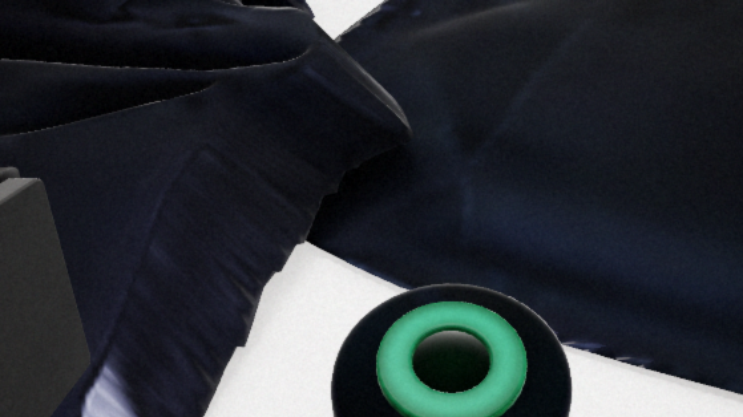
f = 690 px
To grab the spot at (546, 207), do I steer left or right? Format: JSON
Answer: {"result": "right"}
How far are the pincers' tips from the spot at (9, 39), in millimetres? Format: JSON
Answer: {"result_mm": 305}
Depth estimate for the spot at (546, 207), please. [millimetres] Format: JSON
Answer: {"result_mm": 313}
